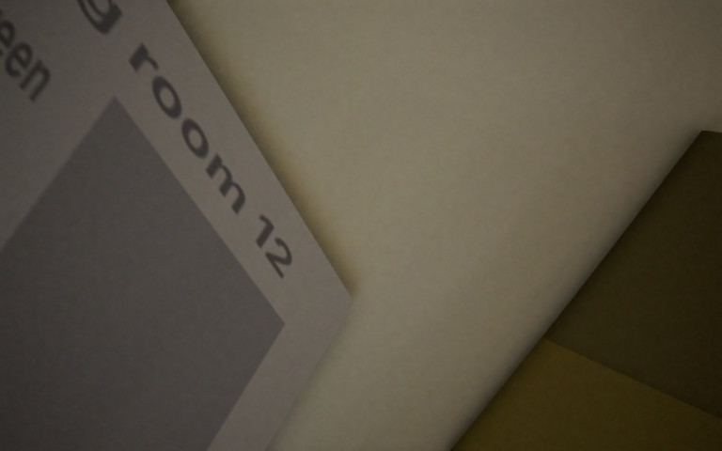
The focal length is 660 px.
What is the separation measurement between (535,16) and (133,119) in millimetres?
128

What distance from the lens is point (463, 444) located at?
219 millimetres

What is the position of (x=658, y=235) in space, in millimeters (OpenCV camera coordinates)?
(117, 4, 258)

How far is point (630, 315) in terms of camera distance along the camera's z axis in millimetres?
235

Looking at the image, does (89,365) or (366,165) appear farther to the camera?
(366,165)

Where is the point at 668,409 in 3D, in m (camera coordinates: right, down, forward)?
(0.095, 0.057, 0.203)

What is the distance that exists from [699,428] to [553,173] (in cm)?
9.0

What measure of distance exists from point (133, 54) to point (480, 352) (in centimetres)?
14.9

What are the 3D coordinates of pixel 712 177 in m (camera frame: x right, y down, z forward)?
(0.144, -0.020, 0.270)

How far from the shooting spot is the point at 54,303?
0.388 feet

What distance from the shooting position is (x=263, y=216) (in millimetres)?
144

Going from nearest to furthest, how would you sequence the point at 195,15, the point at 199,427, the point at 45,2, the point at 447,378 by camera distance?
the point at 45,2 → the point at 195,15 → the point at 199,427 → the point at 447,378

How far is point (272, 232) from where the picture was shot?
0.147 m

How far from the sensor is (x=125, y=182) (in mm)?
122

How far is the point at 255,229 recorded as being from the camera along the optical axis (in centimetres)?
14.3

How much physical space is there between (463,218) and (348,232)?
45mm

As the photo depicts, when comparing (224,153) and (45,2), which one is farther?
(224,153)

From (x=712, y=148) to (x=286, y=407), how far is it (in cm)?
22.1

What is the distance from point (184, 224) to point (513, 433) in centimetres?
13.8

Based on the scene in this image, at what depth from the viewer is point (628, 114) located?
24.7cm

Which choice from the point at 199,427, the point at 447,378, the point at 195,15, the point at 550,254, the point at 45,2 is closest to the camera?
the point at 45,2

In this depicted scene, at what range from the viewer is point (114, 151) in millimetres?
119

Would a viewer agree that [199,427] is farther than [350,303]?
No
